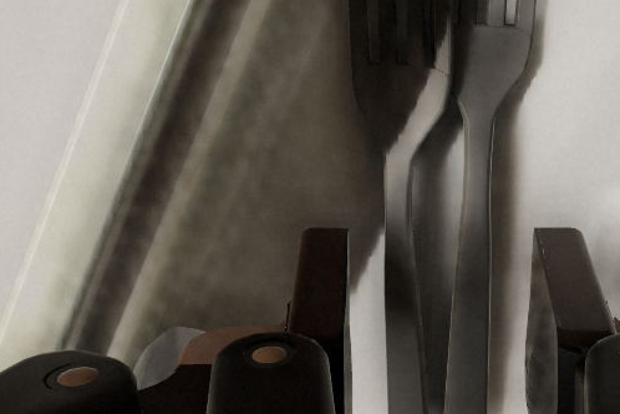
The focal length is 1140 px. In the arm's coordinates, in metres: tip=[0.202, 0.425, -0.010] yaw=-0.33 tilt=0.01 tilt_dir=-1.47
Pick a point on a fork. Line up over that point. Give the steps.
Fork: pixel (402, 95)
Where the gripper would land: (446, 253)
Offset right in the image ≈ -0.006 m
Offset up in the image ≈ 0.027 m
Image right, in the arm's axes = (cos(yaw), sin(yaw)) = (cos(-0.33), sin(-0.33)) = (0.946, -0.324)
Image up, in the arm's axes = (-sin(yaw), cos(yaw)) = (0.324, 0.946)
Move = offset right * image right + offset up * image up = -0.006 * (0.946, -0.324) + 0.027 * (0.324, 0.946) = (0.003, 0.027) m
New position = tip + move = (0.202, 0.425) + (0.003, 0.027) = (0.205, 0.452) m
Length of the move = sqrt(0.003^2 + 0.027^2) = 0.027 m
Already lined up (within 0.02 m)? 0.027 >= 0.02, so no
